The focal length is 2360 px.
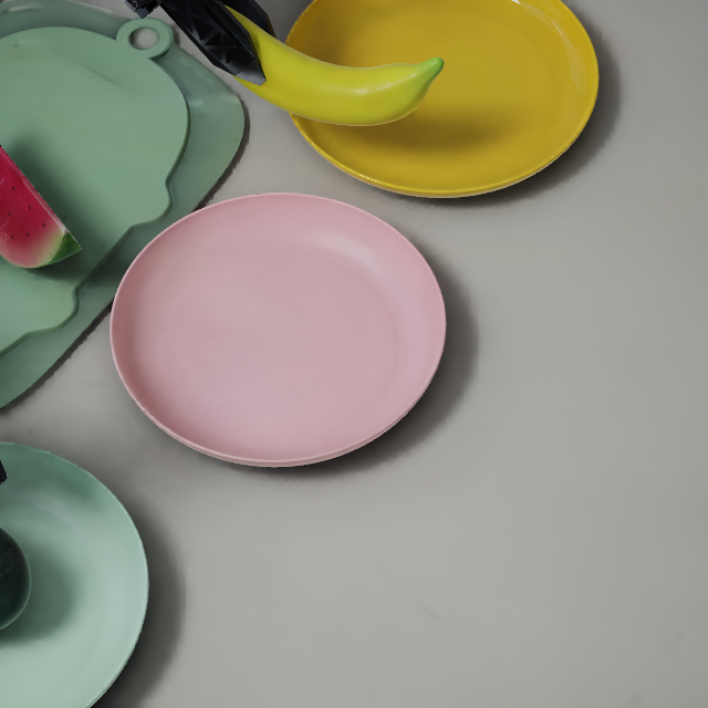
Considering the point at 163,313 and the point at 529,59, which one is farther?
the point at 529,59

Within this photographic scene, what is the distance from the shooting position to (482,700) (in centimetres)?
123.3

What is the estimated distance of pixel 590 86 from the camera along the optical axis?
146.5 centimetres

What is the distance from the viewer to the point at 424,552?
50.66 inches

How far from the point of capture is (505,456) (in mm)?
1324

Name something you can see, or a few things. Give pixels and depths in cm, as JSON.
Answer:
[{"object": "yellow banana", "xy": [336, 84], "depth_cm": 138.3}, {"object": "pink plate", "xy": [290, 357], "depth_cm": 135.8}]

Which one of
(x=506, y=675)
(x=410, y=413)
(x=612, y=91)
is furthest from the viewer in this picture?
(x=612, y=91)

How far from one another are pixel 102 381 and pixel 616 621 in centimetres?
32.6

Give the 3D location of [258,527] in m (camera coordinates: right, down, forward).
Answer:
(-0.053, 0.095, 1.297)

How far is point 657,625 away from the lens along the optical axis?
1.259 m

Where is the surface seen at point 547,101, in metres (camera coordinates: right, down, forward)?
(0.121, -0.158, 1.473)

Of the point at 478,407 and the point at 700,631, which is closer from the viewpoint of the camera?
the point at 700,631

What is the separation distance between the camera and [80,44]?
1.501 metres

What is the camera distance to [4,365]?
135.8 cm

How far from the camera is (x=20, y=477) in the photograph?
4.271 feet

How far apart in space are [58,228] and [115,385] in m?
0.096

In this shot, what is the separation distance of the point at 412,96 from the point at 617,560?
29.9 centimetres

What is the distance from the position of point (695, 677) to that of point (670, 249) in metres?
0.288
